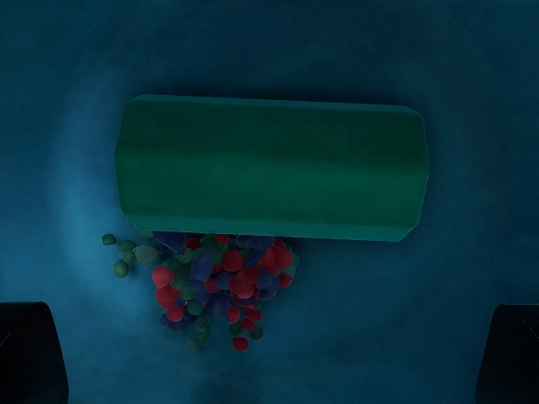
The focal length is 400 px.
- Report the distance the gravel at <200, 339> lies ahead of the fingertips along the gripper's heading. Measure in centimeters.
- Projected onto the approach axis, the distance from the fingertips to the gravel at <200, 339> comes to 4.1 cm.
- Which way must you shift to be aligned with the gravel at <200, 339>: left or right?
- Relative to my fingers, the gravel at <200, 339> is on my left.
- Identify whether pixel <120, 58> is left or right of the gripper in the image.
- With the gripper as reference, pixel <120, 58> sits to the left.
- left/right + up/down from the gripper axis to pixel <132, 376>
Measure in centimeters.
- The sideways and vertical offset from the gripper's axis to pixel <132, 376> is 3.9 cm left and 4.1 cm down.
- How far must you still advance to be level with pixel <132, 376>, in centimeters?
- The forward distance from the fingertips along the gripper's axis to pixel <132, 376> is 3.0 cm.
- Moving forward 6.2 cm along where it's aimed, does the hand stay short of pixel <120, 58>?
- no
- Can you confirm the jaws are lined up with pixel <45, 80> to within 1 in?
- no
